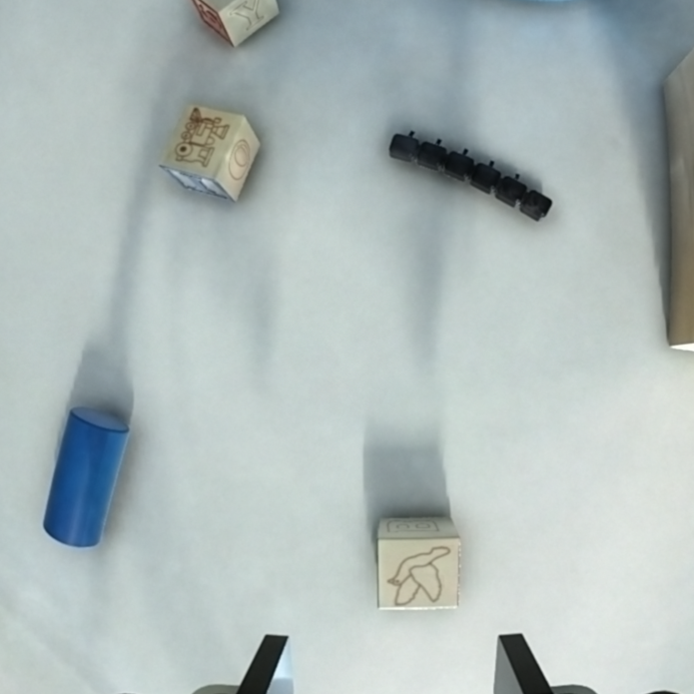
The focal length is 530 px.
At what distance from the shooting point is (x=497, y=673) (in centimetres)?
12.6

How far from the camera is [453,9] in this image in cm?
22.8

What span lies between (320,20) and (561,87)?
124 millimetres

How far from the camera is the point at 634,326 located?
0.696ft

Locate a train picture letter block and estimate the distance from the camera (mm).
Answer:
[216, 138], 202 mm

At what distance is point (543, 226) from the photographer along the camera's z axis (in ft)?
0.716

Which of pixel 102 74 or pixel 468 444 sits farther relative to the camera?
pixel 102 74

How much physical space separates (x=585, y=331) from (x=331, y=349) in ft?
0.362

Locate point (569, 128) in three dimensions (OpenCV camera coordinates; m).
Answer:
(0.103, -0.104, 0.220)

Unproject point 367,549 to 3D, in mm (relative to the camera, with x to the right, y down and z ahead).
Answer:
(8, 87, 216)

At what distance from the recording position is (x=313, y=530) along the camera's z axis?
0.718 feet

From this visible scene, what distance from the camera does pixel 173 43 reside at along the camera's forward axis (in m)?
0.240

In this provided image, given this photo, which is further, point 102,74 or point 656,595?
point 102,74

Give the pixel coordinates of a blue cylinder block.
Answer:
(83, 458)

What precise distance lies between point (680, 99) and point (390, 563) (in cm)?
24.5

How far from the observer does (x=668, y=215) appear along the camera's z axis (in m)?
0.213

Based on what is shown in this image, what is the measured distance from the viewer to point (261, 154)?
0.758 feet

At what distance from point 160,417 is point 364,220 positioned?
125 mm
